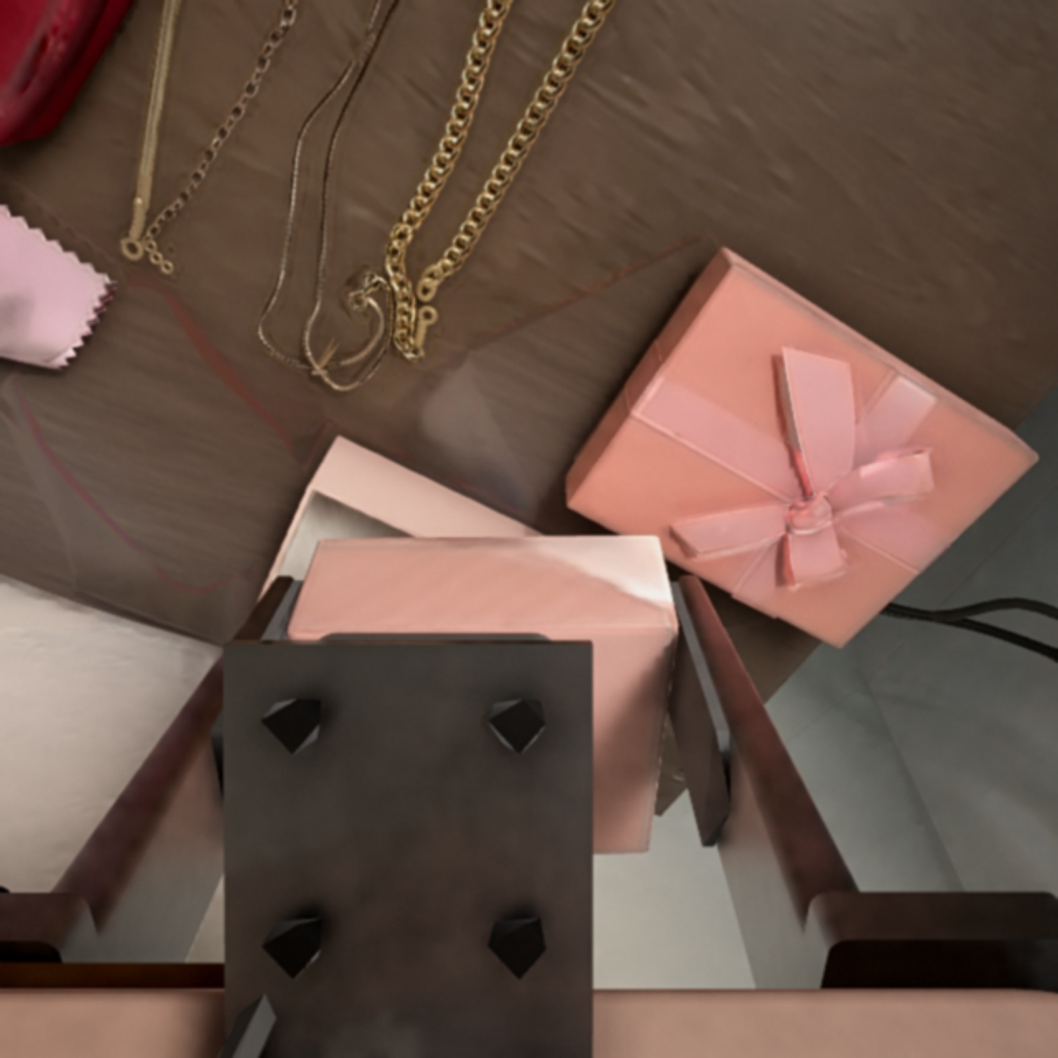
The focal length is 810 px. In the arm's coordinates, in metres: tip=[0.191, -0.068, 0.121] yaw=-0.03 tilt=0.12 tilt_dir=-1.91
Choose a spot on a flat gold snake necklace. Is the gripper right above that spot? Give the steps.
Flat gold snake necklace: pixel (147, 146)
Where the gripper would land: (507, 480)
Error right in the picture ~ -0.083 m
Error up in the picture ~ 0.087 m
Picture right, in the arm's axes = (cos(yaw), sin(yaw)) = (cos(-0.03), sin(-0.03)) = (1.000, -0.030)
Picture up, in the arm's axes = (-sin(yaw), cos(yaw)) = (0.030, 1.000)
Move = error right * picture right + error up * picture up = -0.083 * (1.000, -0.030) + 0.087 * (0.030, 1.000) = (-0.080, 0.089) m
Target = tip + move = (0.191, -0.068) + (-0.080, 0.089) = (0.111, 0.021) m
Length of the move = sqrt((-0.080)**2 + 0.089**2) = 0.120 m
Lined up (within 0.02 m)? 0.120 >= 0.02, so no
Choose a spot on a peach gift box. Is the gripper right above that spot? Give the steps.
Peach gift box: pixel (827, 526)
Where the gripper would land: (507, 480)
Error right in the picture ~ 0.081 m
Error up in the picture ~ 0.005 m (measured parallel to the ground, though from here the point appears below the landing spot)
Picture right, in the arm's axes = (cos(yaw), sin(yaw)) = (cos(-0.03), sin(-0.03)) = (1.000, -0.030)
Picture up, in the arm's axes = (-sin(yaw), cos(yaw)) = (0.030, 1.000)
Move = error right * picture right + error up * picture up = 0.081 * (1.000, -0.030) + 0.005 * (0.030, 1.000) = (0.081, 0.003) m
Target = tip + move = (0.191, -0.068) + (0.081, 0.003) = (0.272, -0.065) m
Length of the move = sqrt(0.081**2 + 0.003**2) = 0.081 m
Lined up (within 0.02 m)? 0.081 >= 0.02, so no
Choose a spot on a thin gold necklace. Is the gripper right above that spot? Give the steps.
Thin gold necklace: pixel (369, 53)
Where the gripper would land: (507, 480)
Error right in the picture ~ -0.029 m
Error up in the picture ~ 0.106 m
Picture right, in the arm's axes = (cos(yaw), sin(yaw)) = (cos(-0.03), sin(-0.03)) = (1.000, -0.030)
Picture up, in the arm's axes = (-sin(yaw), cos(yaw)) = (0.030, 1.000)
Move = error right * picture right + error up * picture up = -0.029 * (1.000, -0.030) + 0.106 * (0.030, 1.000) = (-0.026, 0.107) m
Target = tip + move = (0.191, -0.068) + (-0.026, 0.107) = (0.165, 0.039) m
Length of the move = sqrt((-0.026)**2 + 0.107**2) = 0.110 m
Lined up (within 0.02 m)? 0.110 >= 0.02, so no
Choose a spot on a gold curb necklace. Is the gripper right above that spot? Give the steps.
Gold curb necklace: pixel (407, 349)
Where the gripper would land: (507, 480)
Error right in the picture ~ -0.025 m
Error up in the picture ~ 0.039 m
Picture right, in the arm's axes = (cos(yaw), sin(yaw)) = (cos(-0.03), sin(-0.03)) = (1.000, -0.030)
Picture up, in the arm's axes = (-sin(yaw), cos(yaw)) = (0.030, 1.000)
Move = error right * picture right + error up * picture up = -0.025 * (1.000, -0.030) + 0.039 * (0.030, 1.000) = (-0.024, 0.040) m
Target = tip + move = (0.191, -0.068) + (-0.024, 0.040) = (0.167, -0.028) m
Length of the move = sqrt((-0.024)**2 + 0.040**2) = 0.047 m
Lined up (within 0.02 m)? 0.047 >= 0.02, so no
